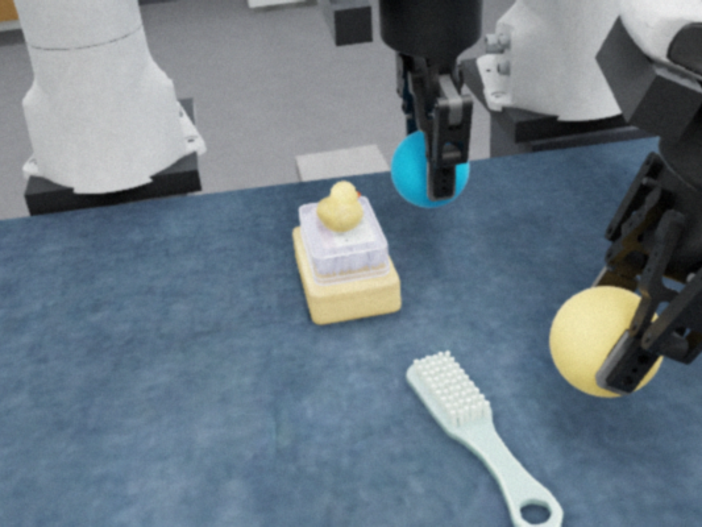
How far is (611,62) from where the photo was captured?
0.442 metres

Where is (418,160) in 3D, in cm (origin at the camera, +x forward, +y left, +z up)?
(68.6, -5.3, 8.1)

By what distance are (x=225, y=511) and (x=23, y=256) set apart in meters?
0.389

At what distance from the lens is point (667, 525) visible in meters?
0.486

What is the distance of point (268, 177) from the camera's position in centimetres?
257.7

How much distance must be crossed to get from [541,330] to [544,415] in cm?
9.3

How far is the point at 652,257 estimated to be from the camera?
45.9 cm

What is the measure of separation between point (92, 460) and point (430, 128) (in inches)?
13.07

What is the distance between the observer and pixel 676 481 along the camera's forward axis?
512mm

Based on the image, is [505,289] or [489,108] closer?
[505,289]

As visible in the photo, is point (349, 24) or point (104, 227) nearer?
point (349, 24)

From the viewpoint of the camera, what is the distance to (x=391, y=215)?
2.649ft

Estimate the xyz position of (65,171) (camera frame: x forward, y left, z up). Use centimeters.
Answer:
(85.8, 28.1, 9.0)

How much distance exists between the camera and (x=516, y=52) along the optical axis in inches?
36.02

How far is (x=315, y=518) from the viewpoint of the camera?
510 mm

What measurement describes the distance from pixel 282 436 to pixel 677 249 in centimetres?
27.2

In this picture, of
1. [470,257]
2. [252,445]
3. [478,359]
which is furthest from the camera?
[470,257]
